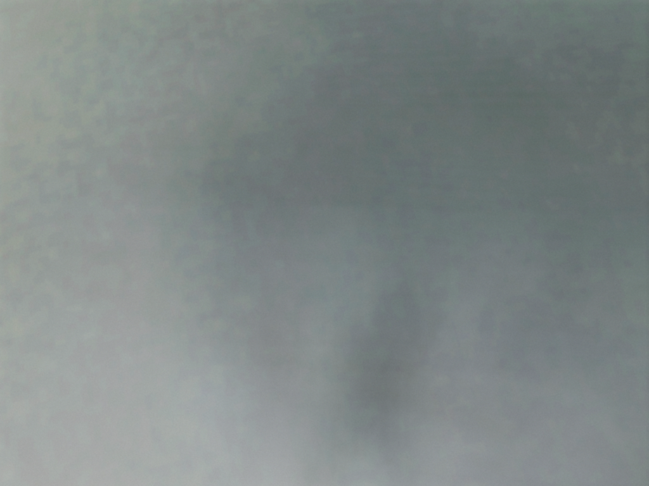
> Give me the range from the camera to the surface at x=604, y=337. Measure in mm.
Its depth is about 107 millimetres.
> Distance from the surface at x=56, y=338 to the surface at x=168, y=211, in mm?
approx 44 millimetres
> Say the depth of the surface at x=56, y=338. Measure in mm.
111 millimetres, roughly.
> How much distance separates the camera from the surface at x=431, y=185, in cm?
11.8 centimetres.
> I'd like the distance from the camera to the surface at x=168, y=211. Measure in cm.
Around 11.8 centimetres.
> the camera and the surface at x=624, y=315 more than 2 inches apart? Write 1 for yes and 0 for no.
1
